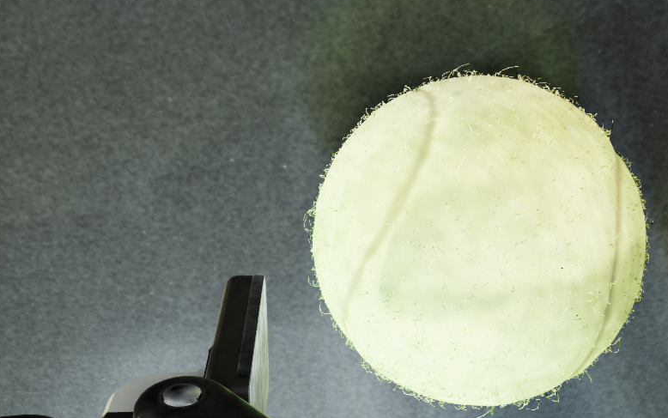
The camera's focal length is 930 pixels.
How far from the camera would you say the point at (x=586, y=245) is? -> Estimated at 0.16 meters.
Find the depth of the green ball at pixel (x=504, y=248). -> Estimated at 0.16 meters.
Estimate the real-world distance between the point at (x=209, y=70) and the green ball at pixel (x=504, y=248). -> I'd say 0.08 meters.
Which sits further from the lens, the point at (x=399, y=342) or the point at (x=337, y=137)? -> I think the point at (x=337, y=137).
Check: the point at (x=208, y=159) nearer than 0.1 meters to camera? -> No
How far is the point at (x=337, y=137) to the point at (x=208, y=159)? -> About 0.03 meters apart.
